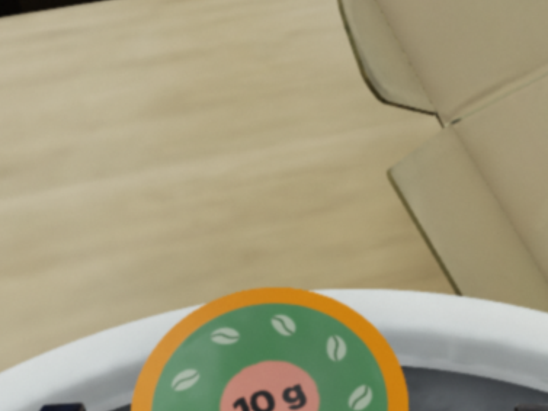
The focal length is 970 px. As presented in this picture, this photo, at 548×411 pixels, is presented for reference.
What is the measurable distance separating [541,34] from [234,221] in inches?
7.42

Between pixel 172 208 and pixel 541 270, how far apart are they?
218 mm

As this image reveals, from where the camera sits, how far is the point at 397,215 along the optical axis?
0.489 m

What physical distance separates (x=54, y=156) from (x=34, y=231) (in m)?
0.052

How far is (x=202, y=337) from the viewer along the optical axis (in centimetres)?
18.4

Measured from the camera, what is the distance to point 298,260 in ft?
1.552

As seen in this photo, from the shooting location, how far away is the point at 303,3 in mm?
603

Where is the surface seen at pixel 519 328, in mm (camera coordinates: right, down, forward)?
(56, 28, 219)

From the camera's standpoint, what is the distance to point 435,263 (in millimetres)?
468

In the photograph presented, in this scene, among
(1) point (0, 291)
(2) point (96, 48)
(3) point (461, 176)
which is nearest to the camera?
(3) point (461, 176)

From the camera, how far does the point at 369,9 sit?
1.138 feet

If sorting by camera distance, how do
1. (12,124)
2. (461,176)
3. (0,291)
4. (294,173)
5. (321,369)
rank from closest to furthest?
(321,369) → (461,176) → (0,291) → (294,173) → (12,124)

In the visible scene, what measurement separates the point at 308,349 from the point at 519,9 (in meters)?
0.233

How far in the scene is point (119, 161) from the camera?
0.522m

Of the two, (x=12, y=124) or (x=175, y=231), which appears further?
(x=12, y=124)

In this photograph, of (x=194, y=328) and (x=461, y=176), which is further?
(x=461, y=176)

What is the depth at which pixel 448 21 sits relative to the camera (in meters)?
0.363

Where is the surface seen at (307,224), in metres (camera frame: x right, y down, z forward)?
(0.017, 0.010, 0.488)

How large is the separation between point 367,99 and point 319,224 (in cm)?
9.5

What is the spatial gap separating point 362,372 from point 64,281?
318mm

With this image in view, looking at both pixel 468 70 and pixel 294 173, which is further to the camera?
pixel 294 173

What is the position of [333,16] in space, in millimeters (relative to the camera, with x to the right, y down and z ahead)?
(37, -116, 594)

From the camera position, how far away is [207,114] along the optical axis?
0.543 m
